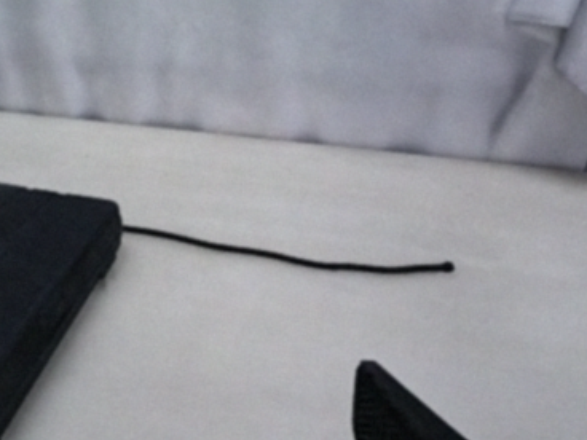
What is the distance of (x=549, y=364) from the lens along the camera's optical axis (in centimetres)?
40.4

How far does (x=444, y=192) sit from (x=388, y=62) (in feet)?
0.70

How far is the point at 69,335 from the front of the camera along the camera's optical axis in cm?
31.1

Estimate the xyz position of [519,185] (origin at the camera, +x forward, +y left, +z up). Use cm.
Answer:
(68.2, -32.3, 6.7)

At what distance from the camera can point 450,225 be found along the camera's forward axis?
0.55 meters

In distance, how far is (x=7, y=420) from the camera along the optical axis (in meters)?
0.24

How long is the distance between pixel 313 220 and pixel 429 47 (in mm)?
347

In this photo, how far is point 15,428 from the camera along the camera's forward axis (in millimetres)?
253

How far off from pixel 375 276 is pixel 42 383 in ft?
1.04

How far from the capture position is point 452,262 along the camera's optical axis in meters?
0.49

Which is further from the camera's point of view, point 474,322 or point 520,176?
point 520,176

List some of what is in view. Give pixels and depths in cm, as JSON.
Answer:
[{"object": "black cord", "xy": [447, 265], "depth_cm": 47.2}]

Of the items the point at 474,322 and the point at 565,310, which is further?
the point at 565,310

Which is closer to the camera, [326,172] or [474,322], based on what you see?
[474,322]

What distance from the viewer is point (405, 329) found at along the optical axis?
1.310ft

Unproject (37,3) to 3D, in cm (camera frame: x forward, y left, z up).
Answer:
(51.8, 43.6, 36.6)

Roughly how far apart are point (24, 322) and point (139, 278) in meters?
0.13

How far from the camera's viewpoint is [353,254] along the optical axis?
18.51 inches
